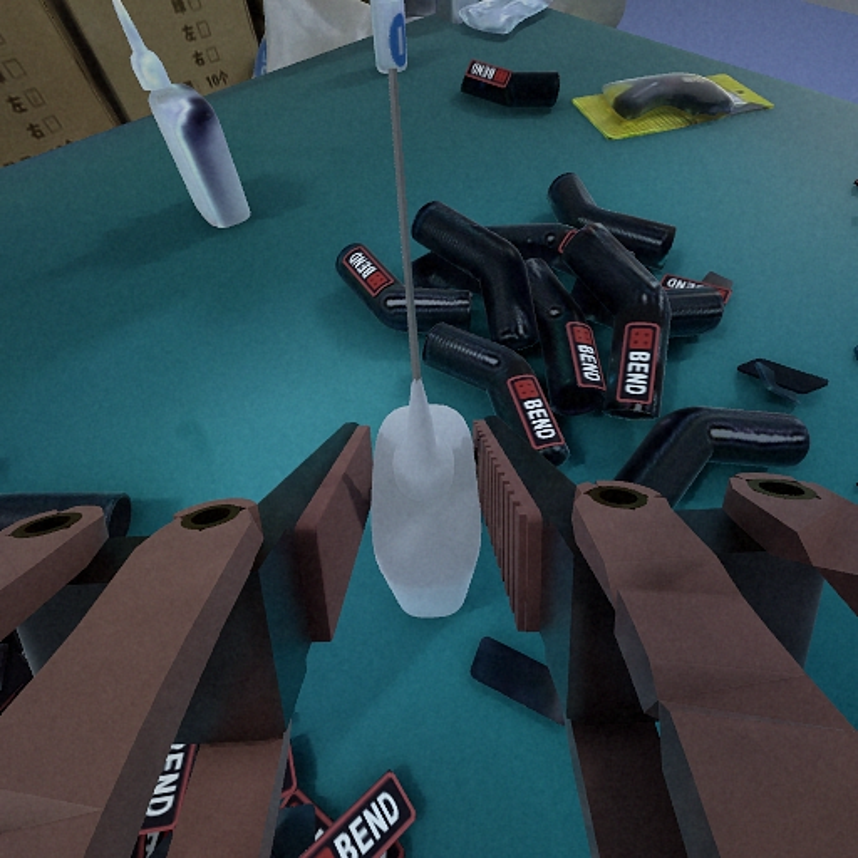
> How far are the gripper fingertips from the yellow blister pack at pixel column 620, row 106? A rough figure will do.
36 centimeters.
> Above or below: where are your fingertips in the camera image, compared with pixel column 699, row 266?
Below.
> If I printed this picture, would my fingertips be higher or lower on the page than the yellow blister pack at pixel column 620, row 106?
Lower.
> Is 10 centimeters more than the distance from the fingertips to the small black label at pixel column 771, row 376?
No.
